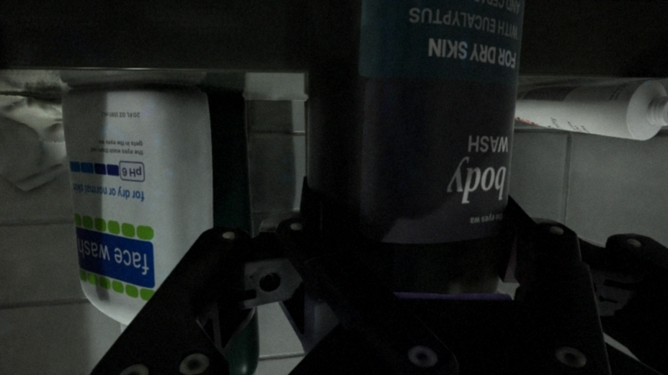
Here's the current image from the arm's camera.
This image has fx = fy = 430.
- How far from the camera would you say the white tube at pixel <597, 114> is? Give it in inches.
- 9.1 inches
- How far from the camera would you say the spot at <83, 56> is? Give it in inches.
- 6.9 inches
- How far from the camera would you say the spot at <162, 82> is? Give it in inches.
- 9.0 inches
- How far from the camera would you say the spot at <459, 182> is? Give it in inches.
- 5.0 inches
